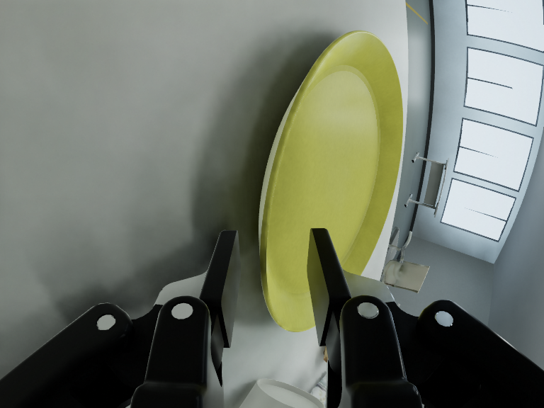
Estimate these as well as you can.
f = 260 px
Prompt: Compared with the spot at pixel (247, 105), is the spot at pixel (300, 137) farther from the camera?
A. No
B. Yes
Response: B. Yes

Prompt: So how much further back is the spot at pixel (256, 336) than the spot at pixel (330, 268), then?
A. 0.073 metres
B. 0.123 metres
C. 0.043 metres
D. 0.209 metres
Response: A. 0.073 metres

Prompt: For this image, is the camera closer to the yellow-green plate at (335, 115) or not, when compared with the spot at pixel (328, 345)?
A. No
B. Yes
Response: A. No

Prompt: Which is closest to the camera between the spot at pixel (246, 129) and the spot at pixel (248, 276)?
A. the spot at pixel (248, 276)
B. the spot at pixel (246, 129)
Response: B. the spot at pixel (246, 129)

Prompt: Could you tell me how far apart the yellow-green plate at (335, 115) and the spot at pixel (328, 345) really are?
A. 0.111 metres
B. 0.056 metres
C. 0.221 metres
D. 0.439 metres
Response: A. 0.111 metres

